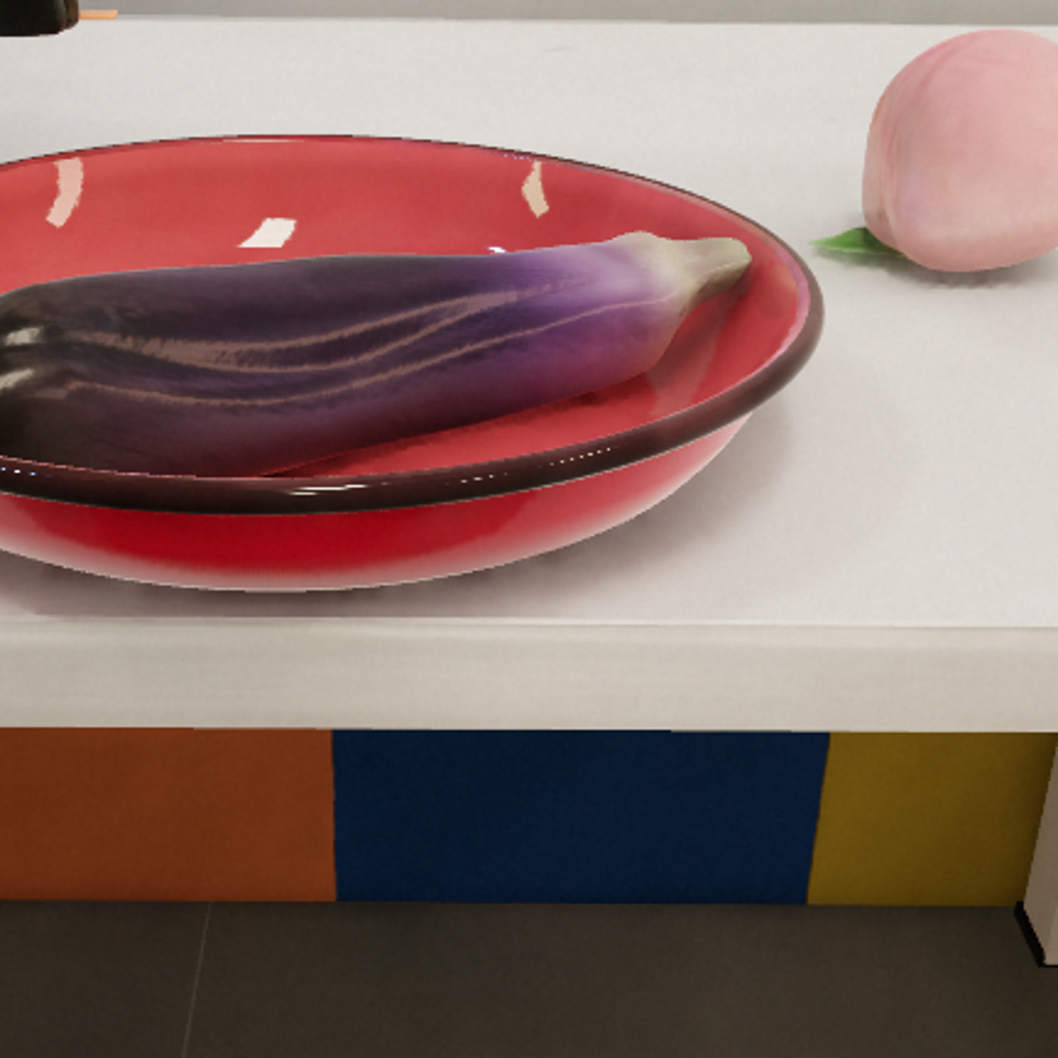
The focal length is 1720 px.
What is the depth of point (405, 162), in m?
0.502
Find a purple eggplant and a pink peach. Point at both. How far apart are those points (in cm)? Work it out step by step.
Purple eggplant: pixel (123, 356), depth ~ 34.3 cm
Pink peach: pixel (973, 160), depth ~ 48.0 cm
Difference in the image plane ~ 22.6 cm
Depth difference = 48.0 - 34.3 = 13.7 cm
Straight-line distance = sqrt(difference in the image plane**2 + depth difference**2) = sqrt(22.6**2 + 13.7**2) = 26.4 cm
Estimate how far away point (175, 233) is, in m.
0.495
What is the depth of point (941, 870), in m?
1.093
